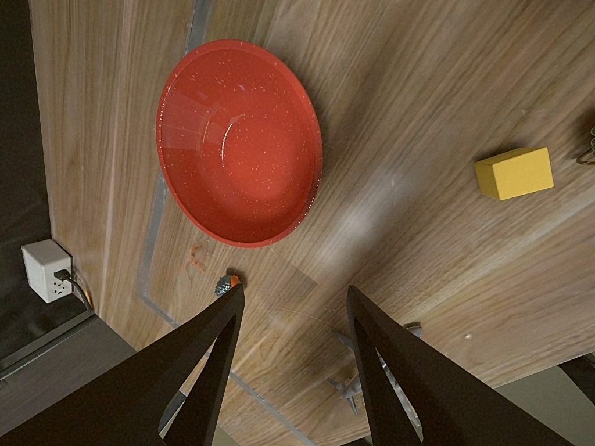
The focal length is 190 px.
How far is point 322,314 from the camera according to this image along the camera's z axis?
9.96 inches

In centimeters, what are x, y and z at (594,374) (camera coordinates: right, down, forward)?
(57.7, 29.6, 37.5)

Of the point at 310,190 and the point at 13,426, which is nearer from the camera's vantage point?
the point at 310,190

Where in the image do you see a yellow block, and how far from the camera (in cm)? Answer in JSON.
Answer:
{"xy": [497, 184], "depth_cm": 13.2}

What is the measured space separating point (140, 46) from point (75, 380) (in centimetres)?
182.7

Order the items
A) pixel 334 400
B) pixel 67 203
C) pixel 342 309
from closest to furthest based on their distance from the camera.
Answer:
1. pixel 342 309
2. pixel 334 400
3. pixel 67 203

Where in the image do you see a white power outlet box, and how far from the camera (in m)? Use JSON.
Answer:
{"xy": [59, 272], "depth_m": 0.433}

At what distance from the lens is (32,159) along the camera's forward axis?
347 millimetres

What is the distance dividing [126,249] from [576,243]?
574mm

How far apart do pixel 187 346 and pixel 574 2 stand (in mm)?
265

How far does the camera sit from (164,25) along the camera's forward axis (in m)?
0.20

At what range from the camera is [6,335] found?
0.47m

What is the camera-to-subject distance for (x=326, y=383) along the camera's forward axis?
0.29 m

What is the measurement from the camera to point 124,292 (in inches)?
16.33

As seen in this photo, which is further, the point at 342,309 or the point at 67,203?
the point at 67,203

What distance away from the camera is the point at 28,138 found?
0.33 meters

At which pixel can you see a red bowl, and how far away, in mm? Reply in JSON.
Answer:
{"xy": [218, 177], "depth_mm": 225}

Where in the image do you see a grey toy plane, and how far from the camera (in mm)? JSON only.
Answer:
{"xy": [352, 389], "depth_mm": 228}

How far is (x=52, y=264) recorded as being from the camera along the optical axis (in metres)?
0.41

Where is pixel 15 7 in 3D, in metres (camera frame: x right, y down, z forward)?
(-0.364, -0.279, 0.249)

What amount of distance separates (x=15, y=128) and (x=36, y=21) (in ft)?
0.54
